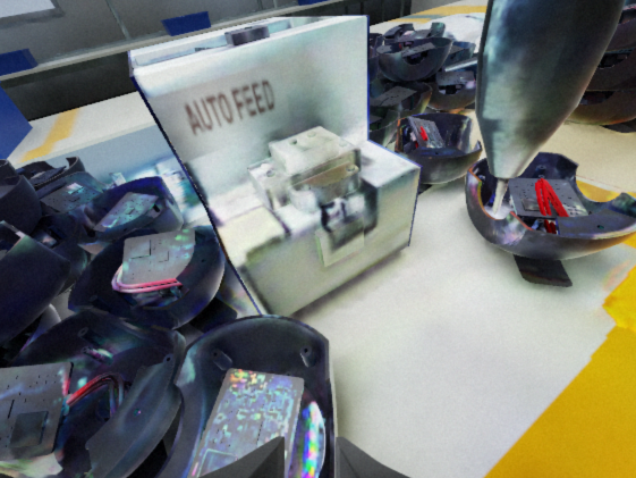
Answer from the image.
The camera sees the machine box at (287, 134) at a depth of 15 centimetres.
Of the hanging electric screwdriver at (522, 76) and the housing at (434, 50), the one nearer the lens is the hanging electric screwdriver.
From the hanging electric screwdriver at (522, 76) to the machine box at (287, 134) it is 11 centimetres.
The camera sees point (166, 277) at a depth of 19 centimetres.
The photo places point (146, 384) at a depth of 12 centimetres.
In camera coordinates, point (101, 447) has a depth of 11 centimetres.
